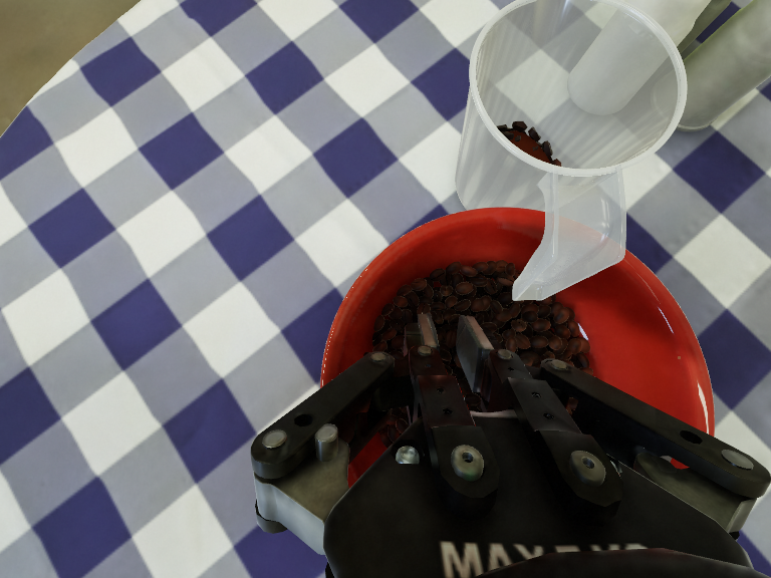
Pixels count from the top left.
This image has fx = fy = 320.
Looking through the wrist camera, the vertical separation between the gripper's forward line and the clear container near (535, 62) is 13.2 centimeters up.
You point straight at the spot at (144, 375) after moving 17.6 centimeters left and 3.6 centimeters down.
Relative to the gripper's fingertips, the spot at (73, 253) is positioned 23.3 centimeters left, 3.0 centimeters up and 4.8 centimeters forward.
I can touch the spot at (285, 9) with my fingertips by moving 10.5 centimeters left, 19.4 centimeters up and 13.8 centimeters forward.
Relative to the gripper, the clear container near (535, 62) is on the right.
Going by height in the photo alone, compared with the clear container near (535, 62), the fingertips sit lower.
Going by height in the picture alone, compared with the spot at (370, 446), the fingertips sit higher.
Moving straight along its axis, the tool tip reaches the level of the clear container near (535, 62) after 3.9 centimeters.
